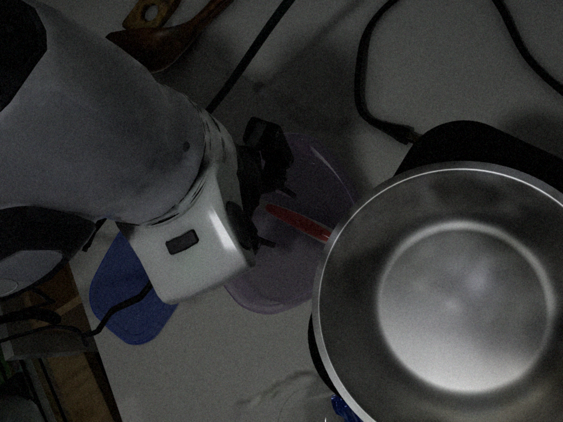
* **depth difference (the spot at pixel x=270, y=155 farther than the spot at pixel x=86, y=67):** 0.260 metres
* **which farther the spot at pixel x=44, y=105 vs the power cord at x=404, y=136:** the power cord at x=404, y=136
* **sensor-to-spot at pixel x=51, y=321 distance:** 0.466 metres
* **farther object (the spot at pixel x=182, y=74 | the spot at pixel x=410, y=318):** the spot at pixel x=182, y=74
